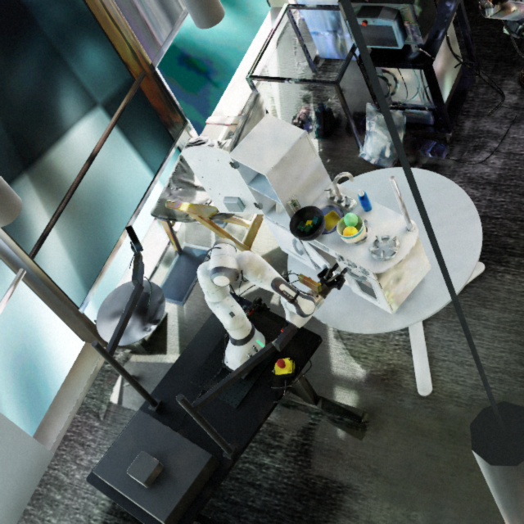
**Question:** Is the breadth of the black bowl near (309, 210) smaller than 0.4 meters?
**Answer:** yes

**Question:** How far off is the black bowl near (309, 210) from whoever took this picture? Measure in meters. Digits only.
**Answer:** 4.44

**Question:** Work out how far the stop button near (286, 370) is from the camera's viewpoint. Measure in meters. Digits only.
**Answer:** 4.37

